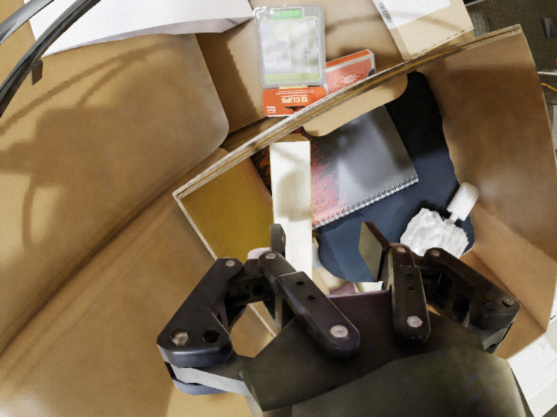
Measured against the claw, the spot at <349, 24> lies right.
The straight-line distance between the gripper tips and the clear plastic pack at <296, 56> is 11.0 inches.
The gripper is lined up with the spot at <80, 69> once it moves 6.4 inches to the left and 4.7 inches up.
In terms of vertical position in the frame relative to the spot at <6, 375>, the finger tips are further up.
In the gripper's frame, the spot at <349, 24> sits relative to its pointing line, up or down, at 8.6 inches up.
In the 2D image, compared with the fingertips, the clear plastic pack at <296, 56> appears higher.
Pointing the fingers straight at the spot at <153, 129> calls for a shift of 5.0 inches to the left and 2.7 inches up.
